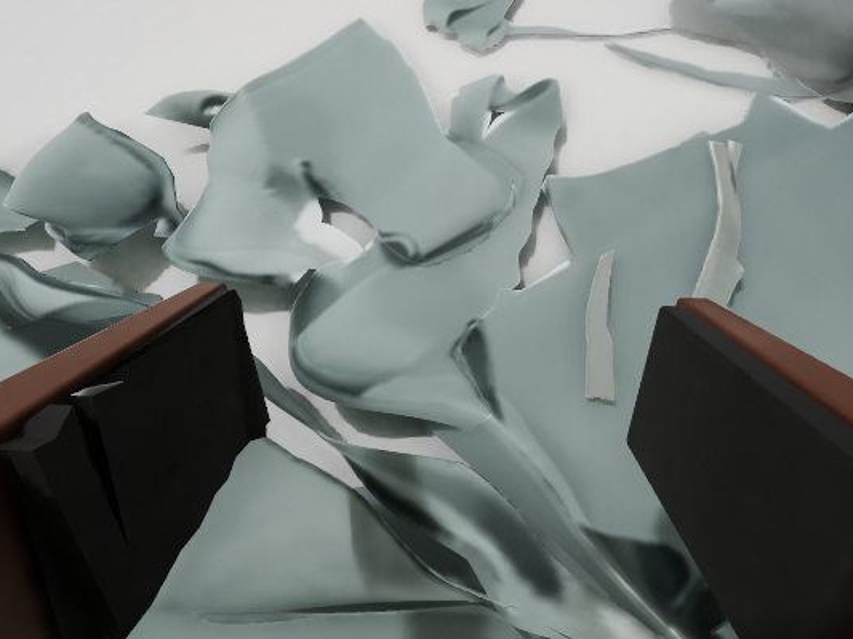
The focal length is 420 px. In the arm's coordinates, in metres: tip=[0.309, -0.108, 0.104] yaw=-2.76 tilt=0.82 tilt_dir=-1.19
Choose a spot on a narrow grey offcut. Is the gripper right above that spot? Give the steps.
Narrow grey offcut: at (722, 255)
Spot straight below the gripper: (440, 432)
Offset right in the image: about 0.094 m
Offset up in the image: about 0.062 m
Image right, in the arm's axes = (cos(yaw), sin(yaw)) = (cos(-2.76), sin(-2.76)) = (-0.928, -0.372)
Image up, in the arm's axes = (-sin(yaw), cos(yaw)) = (0.372, -0.928)
Move = offset right * image right + offset up * image up = 0.094 * (-0.928, -0.372) + 0.062 * (0.372, -0.928) = (-0.064, -0.093) m
New position = tip + move = (0.309, -0.108) + (-0.064, -0.093) = (0.245, -0.201) m
Length of the move = sqrt((-0.064)^2 + (-0.093)^2) = 0.113 m
Lined up (within 0.02 m)? 0.113 >= 0.02, so no
